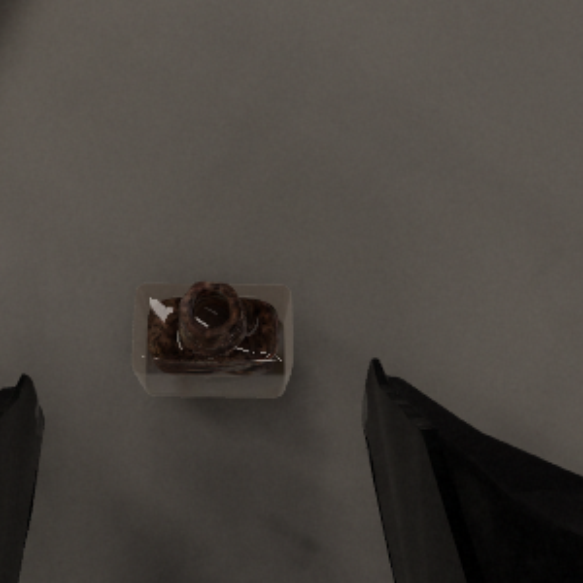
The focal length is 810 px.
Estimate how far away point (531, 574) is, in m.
0.078
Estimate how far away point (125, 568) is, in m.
0.187
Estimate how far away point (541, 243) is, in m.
0.213
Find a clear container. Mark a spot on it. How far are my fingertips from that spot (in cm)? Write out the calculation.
Where the fingertips would meet: pixel (200, 368), depth ≈ 14.2 cm
Clear container: pixel (236, 325), depth ≈ 15.9 cm
Ahead = object depth - fingertip depth = 15.9 - 14.2 = 1.7 cm
Right of the fingertips ≈ 0.6 cm
Down from the fingertips ≈ -0.6 cm
Total distance = sqrt(ahead^2 + right^2 + down^2) = sqrt(1.7^2 + 0.6^2 + (-0.6)^2) = 1.9 cm
